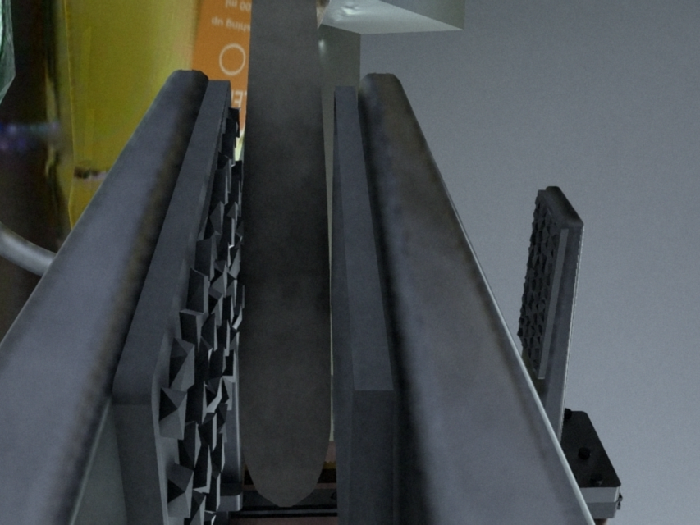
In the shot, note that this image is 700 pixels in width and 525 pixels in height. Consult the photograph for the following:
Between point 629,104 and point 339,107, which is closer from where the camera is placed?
point 339,107

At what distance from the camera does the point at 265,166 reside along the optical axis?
0.092 meters

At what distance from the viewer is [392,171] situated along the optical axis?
0.066 m

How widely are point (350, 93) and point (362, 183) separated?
20 millimetres

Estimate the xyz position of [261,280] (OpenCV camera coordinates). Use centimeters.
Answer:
(-0.9, 0.2, 9.4)

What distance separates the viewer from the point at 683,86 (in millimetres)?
1018

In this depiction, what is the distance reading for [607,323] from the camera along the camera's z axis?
3.570 ft

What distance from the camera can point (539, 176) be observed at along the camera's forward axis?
1.104 m

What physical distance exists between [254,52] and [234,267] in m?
0.023

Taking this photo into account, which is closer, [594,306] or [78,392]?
[78,392]

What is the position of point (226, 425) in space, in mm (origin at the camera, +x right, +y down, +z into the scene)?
(-36, 47, 256)

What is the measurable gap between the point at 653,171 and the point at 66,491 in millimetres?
1077

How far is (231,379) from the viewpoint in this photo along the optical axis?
81 mm

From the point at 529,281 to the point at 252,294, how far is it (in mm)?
182

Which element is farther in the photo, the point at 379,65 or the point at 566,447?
the point at 379,65

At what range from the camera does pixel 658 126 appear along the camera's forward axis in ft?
3.395

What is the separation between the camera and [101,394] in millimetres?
43

